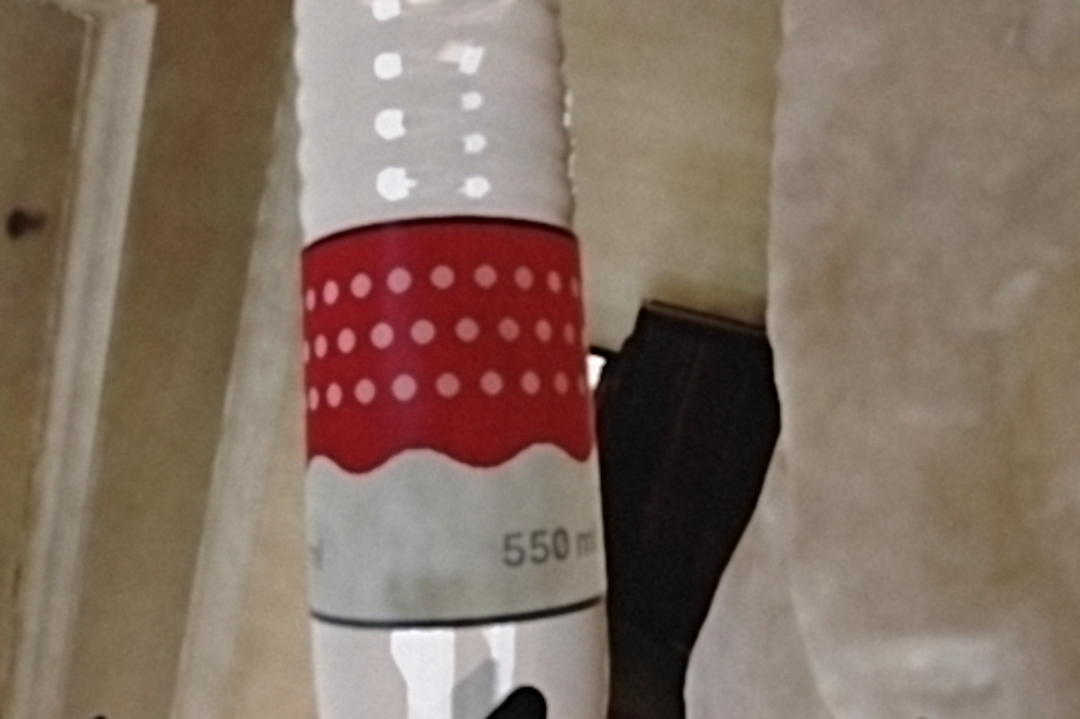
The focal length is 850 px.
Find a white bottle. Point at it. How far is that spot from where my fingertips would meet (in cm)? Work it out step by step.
Where the fingertips would meet: pixel (507, 685), depth ≈ 11.8 cm
White bottle: pixel (452, 397), depth ≈ 15.7 cm
Ahead = object depth - fingertip depth = 15.7 - 11.8 = 3.9 cm
Right of the fingertips ≈ -0.9 cm
Down from the fingertips ≈ -3.8 cm
Straight-line distance = √(ahead² + right² + down²) = √(3.9² + (-0.9)² + (-3.8)²) = 5.5 cm
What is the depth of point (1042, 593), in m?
0.36
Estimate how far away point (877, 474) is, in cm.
46.2
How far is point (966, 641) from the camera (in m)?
0.37
